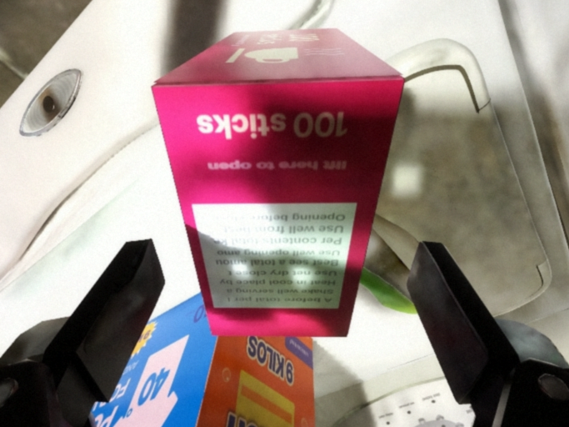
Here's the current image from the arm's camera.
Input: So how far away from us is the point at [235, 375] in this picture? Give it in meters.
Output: roughly 0.26 m
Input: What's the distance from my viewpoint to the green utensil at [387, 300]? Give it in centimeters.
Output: roughly 32 cm
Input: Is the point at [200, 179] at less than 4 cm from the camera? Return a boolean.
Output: false
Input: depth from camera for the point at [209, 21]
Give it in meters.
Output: roughly 0.22 m
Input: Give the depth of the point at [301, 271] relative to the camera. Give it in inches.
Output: roughly 5 in
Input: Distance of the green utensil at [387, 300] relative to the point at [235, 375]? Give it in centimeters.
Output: roughly 18 cm
